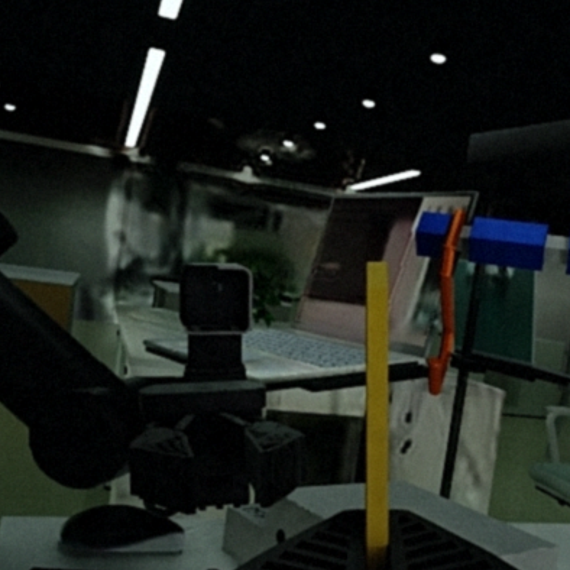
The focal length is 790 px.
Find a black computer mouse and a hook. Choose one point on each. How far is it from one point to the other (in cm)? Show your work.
Black computer mouse: pixel (101, 531), depth ≈ 70.4 cm
Hook: pixel (446, 290), depth ≈ 40.4 cm
Offset in the image plane ≈ 34.0 cm
Depth offset = 70.4 − 40.4 = 30.0 cm
Total distance = √(offset in the image plane² + depth offset²) = √(34.0² + 30.0²) = 45.3 cm
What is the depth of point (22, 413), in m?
0.612
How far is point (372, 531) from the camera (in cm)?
13.8
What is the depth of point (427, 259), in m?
1.033
